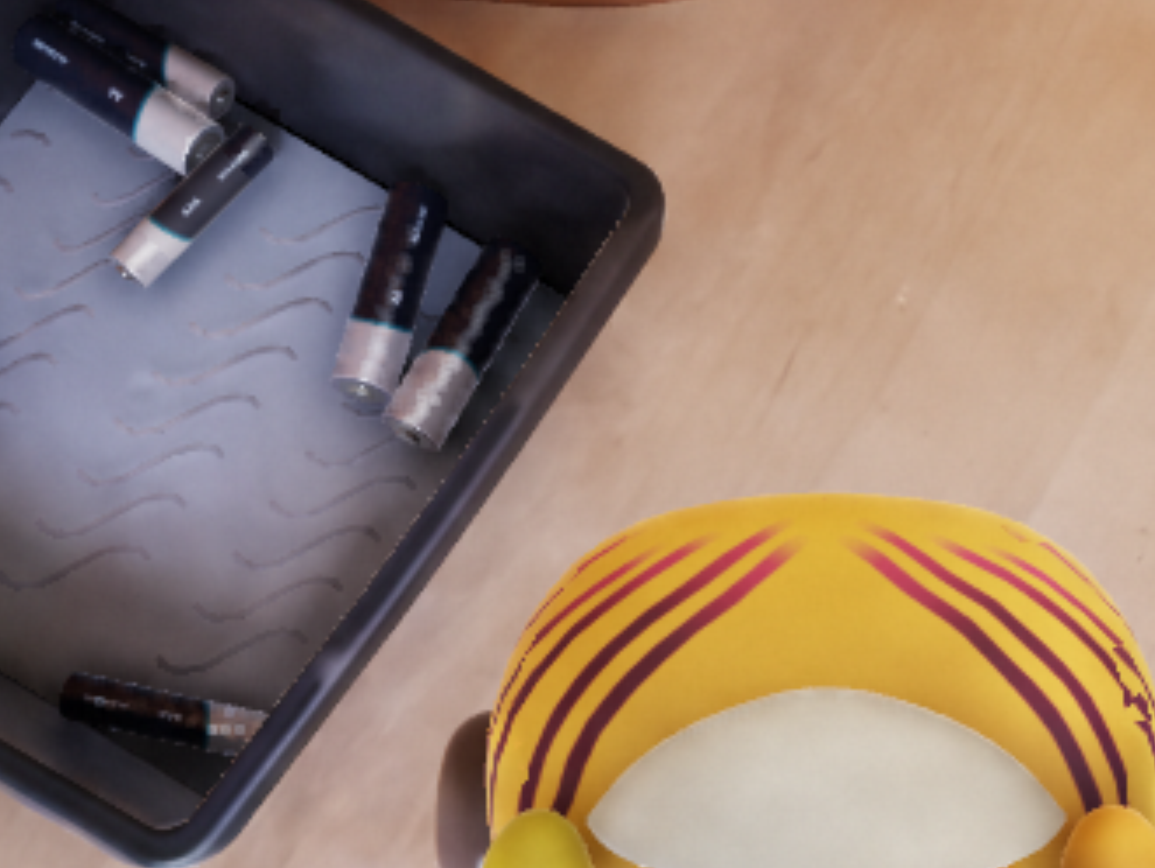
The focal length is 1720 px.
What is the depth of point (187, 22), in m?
0.39
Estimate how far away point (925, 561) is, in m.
0.20
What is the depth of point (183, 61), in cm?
39.4
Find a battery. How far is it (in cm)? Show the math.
Position in the image: (134, 257)
Edges: (121, 276), (260, 137)
Size in the image = √((260 − 121)² + (276 − 137)²) = 197 px
Actual size ≈ 4.4 cm
Depth = focal length × actual size / size in the image = 1720 × 4.4 / 197 = 38.4 cm
